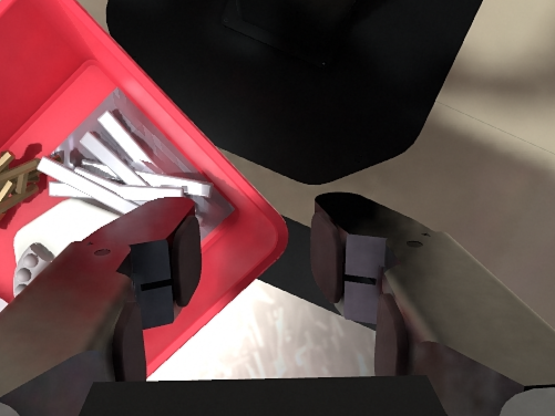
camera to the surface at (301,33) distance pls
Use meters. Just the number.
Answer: 0.684
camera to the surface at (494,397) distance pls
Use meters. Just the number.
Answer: 0.104
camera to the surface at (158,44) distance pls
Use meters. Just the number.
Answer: 0.765
